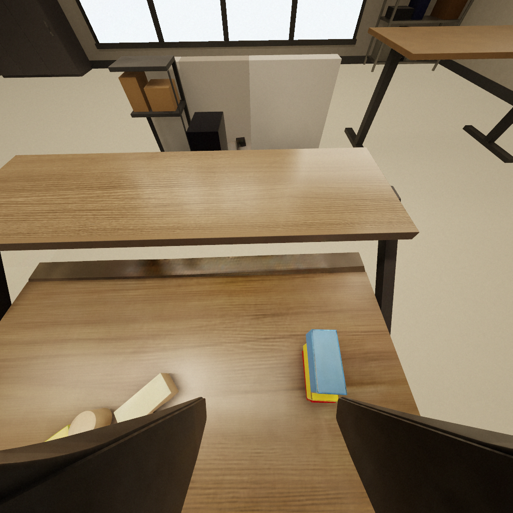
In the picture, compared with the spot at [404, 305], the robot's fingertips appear lower.
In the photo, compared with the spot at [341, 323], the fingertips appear lower.
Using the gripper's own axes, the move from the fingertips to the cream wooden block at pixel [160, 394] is 126 mm left, 135 mm down and 130 mm forward.
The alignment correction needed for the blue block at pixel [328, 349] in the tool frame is 72 mm right and 62 mm down.
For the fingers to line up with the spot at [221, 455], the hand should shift 48 mm left.
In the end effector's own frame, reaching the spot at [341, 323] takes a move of 131 mm right, 89 mm down and 214 mm forward.
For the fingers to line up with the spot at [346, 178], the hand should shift 135 mm right.
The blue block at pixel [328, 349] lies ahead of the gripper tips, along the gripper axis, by 116 mm.
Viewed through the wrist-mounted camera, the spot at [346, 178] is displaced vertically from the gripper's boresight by 138 mm up.
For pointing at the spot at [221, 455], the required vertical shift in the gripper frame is down.
